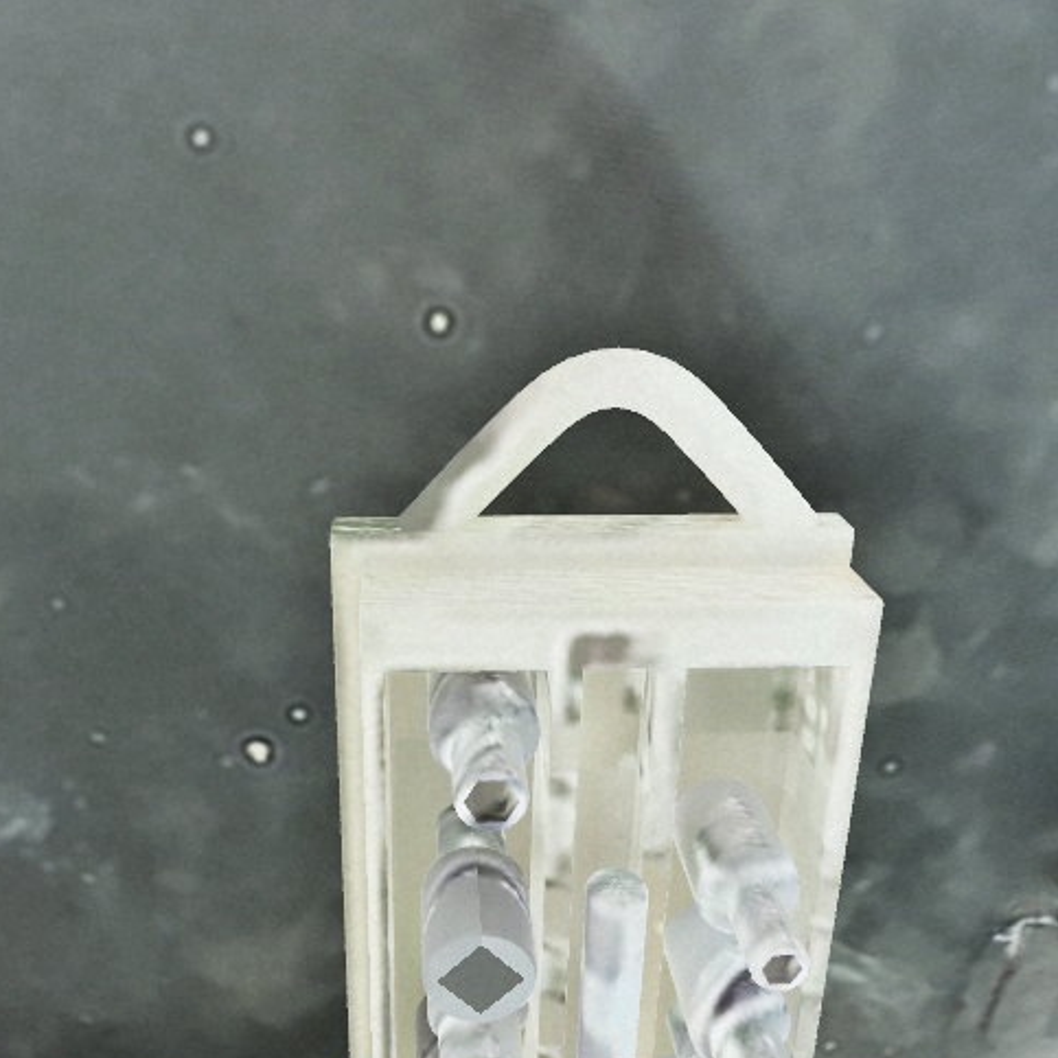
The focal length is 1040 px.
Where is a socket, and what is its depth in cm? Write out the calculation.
Pixel: (469, 905)
Opposite edges: (423, 914), (529, 911)
Size in the image = √((529 - 423)² + (914 - 911)²) = 106 px
Real size ≈ 1.1 cm
Depth = focal length × real size / size in the image = 1040 × 1.1 / 106 = 10.8 cm
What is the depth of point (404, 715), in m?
0.124
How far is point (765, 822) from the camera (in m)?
0.122
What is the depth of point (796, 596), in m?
0.108
